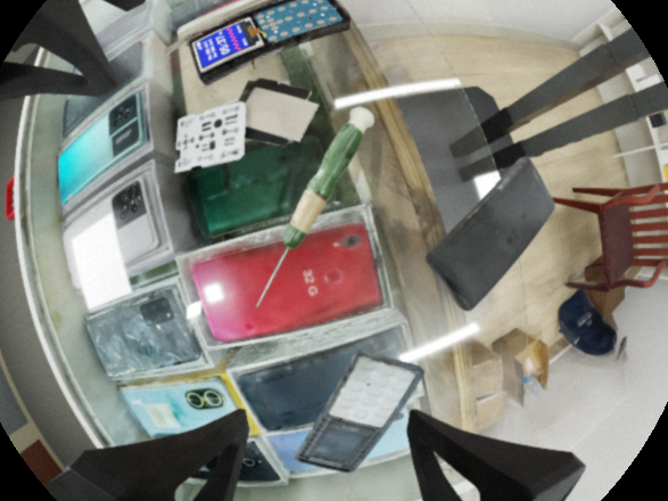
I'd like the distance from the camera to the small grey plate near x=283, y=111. 0.138 m
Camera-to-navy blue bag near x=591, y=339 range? 0.914 m
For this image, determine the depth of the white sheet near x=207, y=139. 0.137 m
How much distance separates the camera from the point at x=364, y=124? 0.132 m
